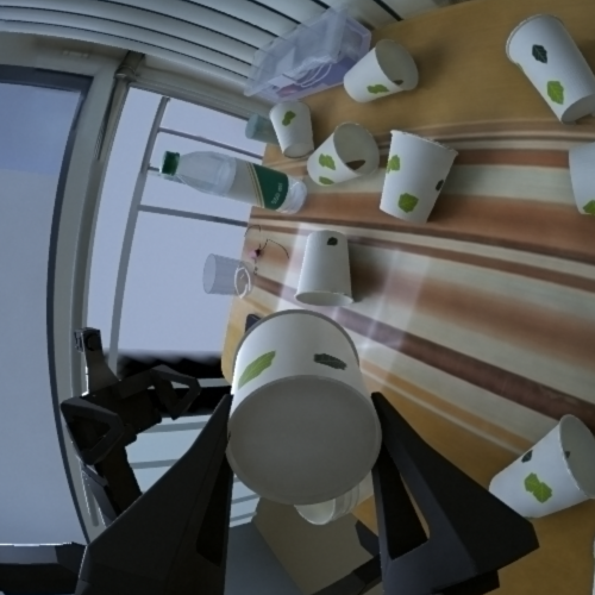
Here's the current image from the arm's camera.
range to pixel 264,375 (cm) = 10
depth at pixel 244,168 (cm) = 41
closest between pixel 528,514 and pixel 330,507 = pixel 528,514
